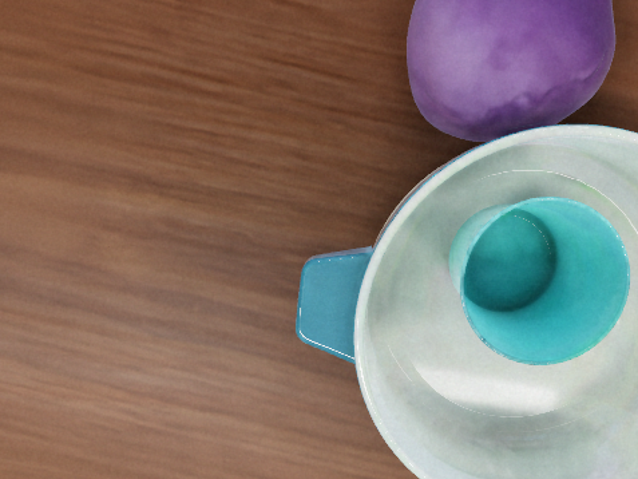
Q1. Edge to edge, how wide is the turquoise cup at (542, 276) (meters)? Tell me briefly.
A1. Probably around 0.050 meters.

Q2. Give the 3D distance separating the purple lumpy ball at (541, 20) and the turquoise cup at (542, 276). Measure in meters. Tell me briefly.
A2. My estimate is 0.097 meters.

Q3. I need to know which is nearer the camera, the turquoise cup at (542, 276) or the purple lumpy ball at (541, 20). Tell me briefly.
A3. Closer: the purple lumpy ball

